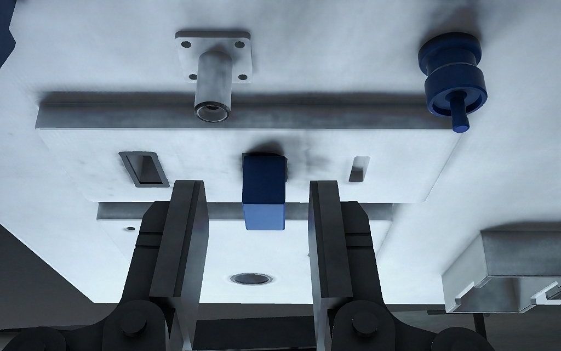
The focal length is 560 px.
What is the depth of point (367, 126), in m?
0.151
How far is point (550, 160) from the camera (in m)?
0.184
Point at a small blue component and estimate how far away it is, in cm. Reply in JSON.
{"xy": [463, 88], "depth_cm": 12.3}
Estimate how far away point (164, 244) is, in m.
0.126
